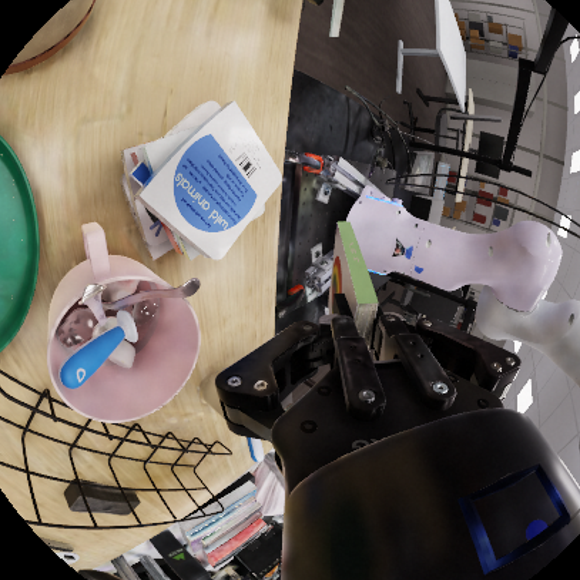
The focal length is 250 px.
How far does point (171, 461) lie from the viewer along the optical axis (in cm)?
34.0

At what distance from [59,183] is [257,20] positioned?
0.27m

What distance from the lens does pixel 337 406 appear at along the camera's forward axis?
75 mm

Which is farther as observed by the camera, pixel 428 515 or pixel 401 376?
pixel 401 376

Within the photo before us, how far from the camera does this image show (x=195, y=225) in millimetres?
179

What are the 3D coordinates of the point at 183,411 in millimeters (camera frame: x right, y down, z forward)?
(-163, 181, 331)

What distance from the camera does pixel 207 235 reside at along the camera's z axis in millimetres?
190

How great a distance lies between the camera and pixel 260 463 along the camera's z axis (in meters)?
0.70

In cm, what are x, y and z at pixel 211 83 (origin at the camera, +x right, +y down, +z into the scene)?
(-8.5, -20.9, 19.1)

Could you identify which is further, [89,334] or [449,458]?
[89,334]

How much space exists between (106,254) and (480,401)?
0.654 feet

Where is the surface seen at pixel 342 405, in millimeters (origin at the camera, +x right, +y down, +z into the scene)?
(17, 37, 75)

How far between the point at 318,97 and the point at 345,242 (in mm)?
361

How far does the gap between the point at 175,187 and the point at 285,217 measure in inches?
11.47

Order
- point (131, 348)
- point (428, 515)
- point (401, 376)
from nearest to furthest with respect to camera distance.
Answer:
1. point (428, 515)
2. point (401, 376)
3. point (131, 348)

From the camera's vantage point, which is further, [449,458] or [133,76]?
[133,76]

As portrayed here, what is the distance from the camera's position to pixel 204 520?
462 mm

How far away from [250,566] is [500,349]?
1310 mm

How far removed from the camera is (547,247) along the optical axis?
0.706 feet

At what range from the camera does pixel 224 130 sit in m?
0.16

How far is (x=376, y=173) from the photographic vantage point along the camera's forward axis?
0.58 metres

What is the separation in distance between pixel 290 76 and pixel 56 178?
294mm

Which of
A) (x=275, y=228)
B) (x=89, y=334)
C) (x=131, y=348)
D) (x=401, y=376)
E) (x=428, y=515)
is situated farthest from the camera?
(x=275, y=228)
